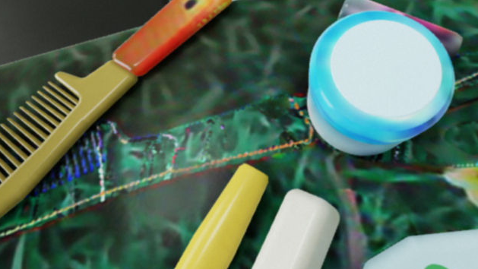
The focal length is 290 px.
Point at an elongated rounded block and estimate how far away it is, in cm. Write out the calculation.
Pixel: (305, 252)
Edge pixels: (269, 230), (325, 256)
Apparent size = √((325 − 269)² + (256 − 230)²) = 62 px
Real size ≈ 2.4 cm
Distance from the camera = focal length × real size ÷ apparent size = 290 × 2.4 ÷ 62 = 11.2 cm
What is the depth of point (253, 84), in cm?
15.3
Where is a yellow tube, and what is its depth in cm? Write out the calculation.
Pixel: (221, 219)
Edge pixels: (199, 227), (237, 248)
Apparent size = √((237 − 199)² + (248 − 227)²) = 43 px
Real size ≈ 1.7 cm
Distance from the camera = focal length × real size ÷ apparent size = 290 × 1.7 ÷ 43 = 11.5 cm
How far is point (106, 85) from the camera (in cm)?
14.7
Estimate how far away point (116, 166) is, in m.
0.14
